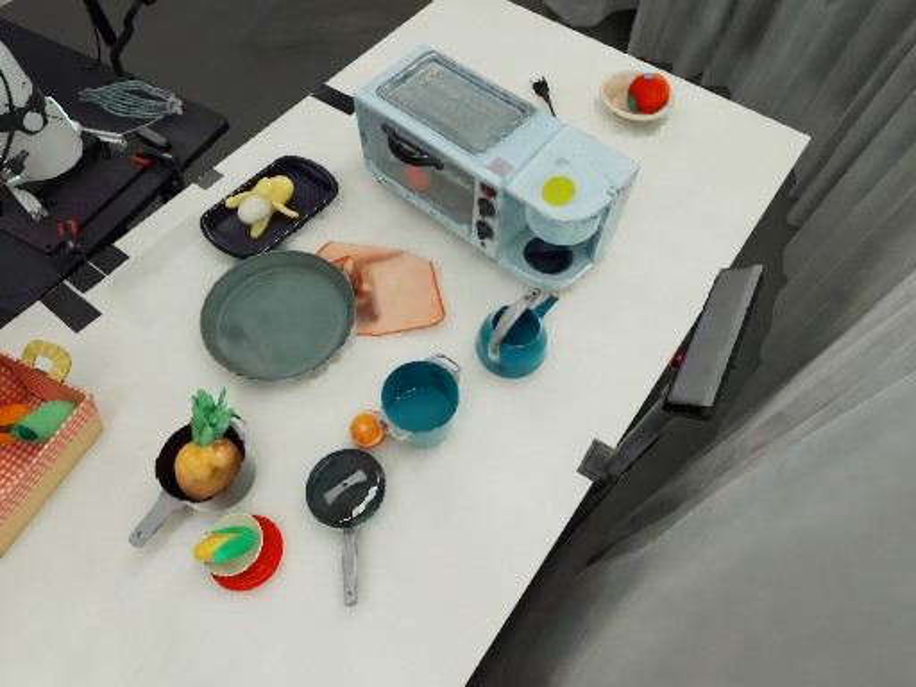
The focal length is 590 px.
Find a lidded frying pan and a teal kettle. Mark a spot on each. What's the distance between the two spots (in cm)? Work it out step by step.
Lidded frying pan: pixel (356, 498), depth ≈ 81.4 cm
Teal kettle: pixel (501, 331), depth ≈ 86.0 cm
Offset in the image plane ≈ 30.9 cm
Depth offset = 86.0 - 81.4 = 4.6 cm
Distance = √(offset in the image plane² + depth offset²) = √(30.9² + 4.6²) = 31.2 cm
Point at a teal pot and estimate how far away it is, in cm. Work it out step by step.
Pixel: (417, 415)
Edge pixels: (411, 446), (426, 359)
Size in pixels = √((426 - 411)² + (446 - 359)²) = 88 px
Real size ≈ 13.0 cm
Depth = focal length · real size / size in pixels = 590 · 13.0 / 88 = 87.2 cm
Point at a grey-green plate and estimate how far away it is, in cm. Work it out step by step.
Pixel: (301, 297)
Edge pixels: (200, 315), (356, 315)
Size in pixels = 356 - 200 = 156 px
Real size ≈ 25.1 cm
Depth = focal length · real size / size in pixels = 590 · 25.1 / 156 = 94.9 cm
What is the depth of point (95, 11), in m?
1.29
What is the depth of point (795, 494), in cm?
38.2
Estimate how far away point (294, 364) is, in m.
0.95
